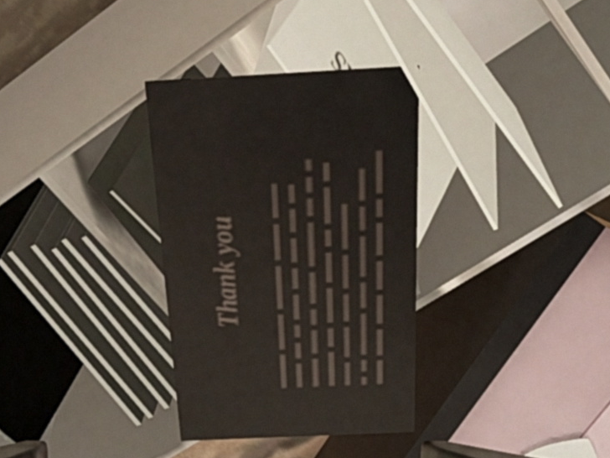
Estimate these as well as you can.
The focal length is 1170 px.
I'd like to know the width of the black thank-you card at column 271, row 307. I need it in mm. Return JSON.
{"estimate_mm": 54}
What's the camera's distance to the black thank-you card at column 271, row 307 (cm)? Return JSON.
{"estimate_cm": 25.6}
